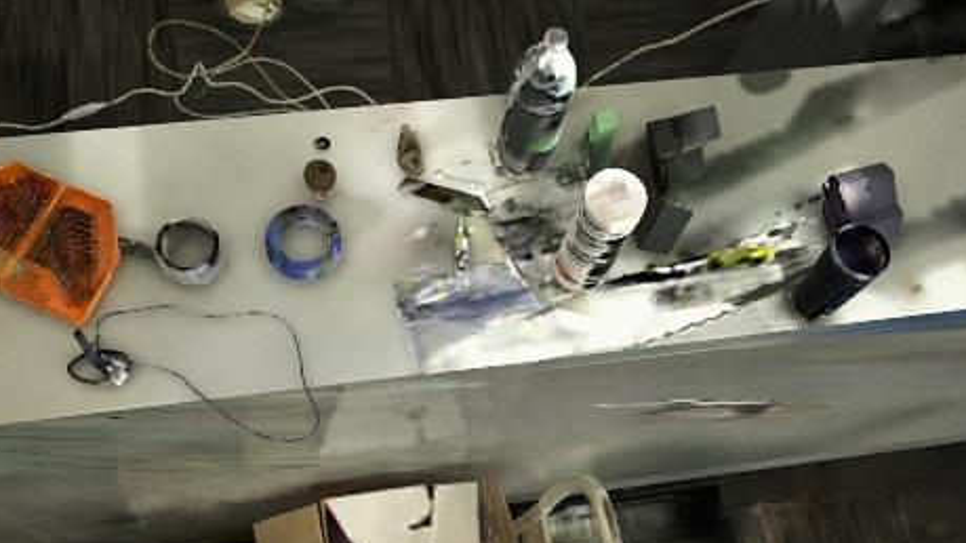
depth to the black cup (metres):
1.36
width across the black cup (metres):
0.08
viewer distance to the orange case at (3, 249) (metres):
1.42
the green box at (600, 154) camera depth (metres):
1.53
